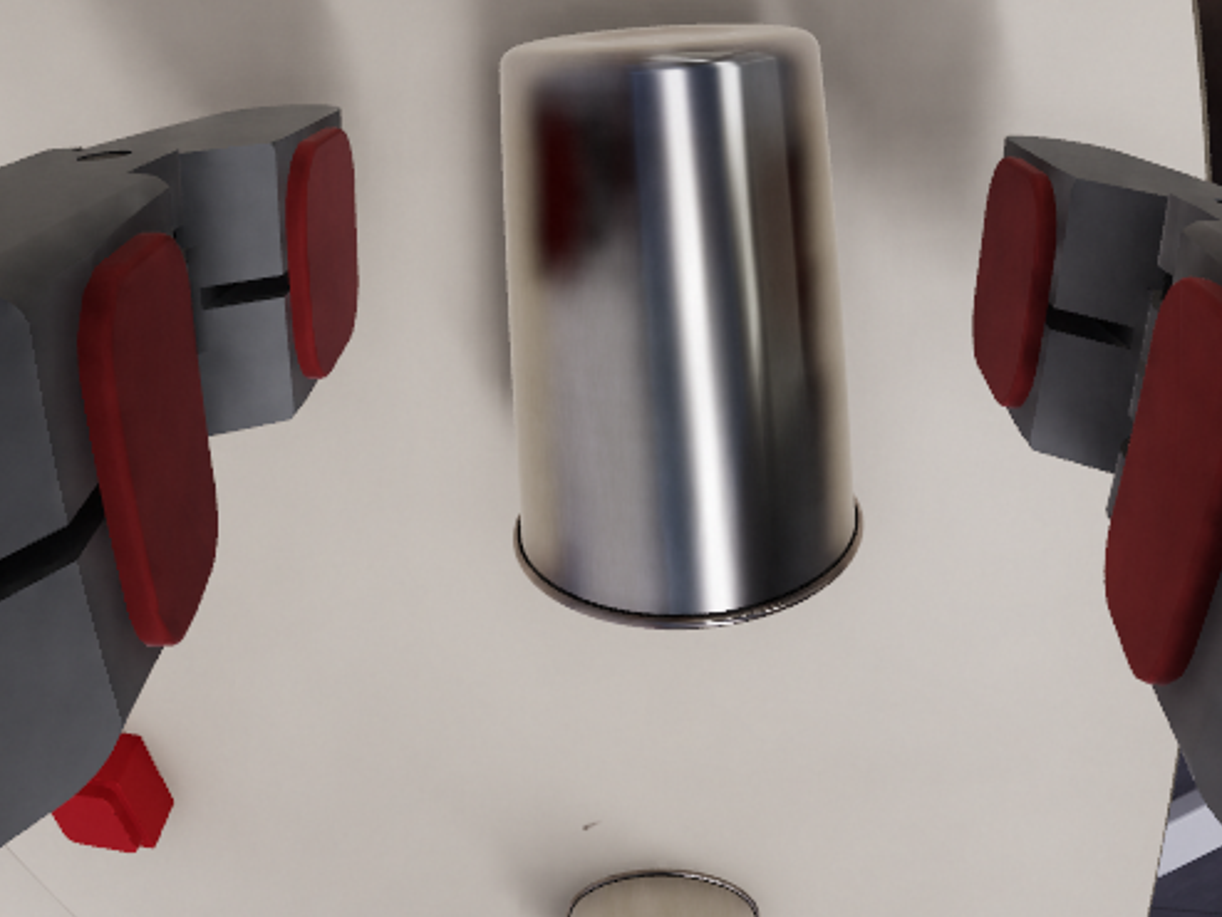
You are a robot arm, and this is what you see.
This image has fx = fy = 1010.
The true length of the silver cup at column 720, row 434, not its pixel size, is 86 mm.
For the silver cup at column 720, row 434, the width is 49 mm.
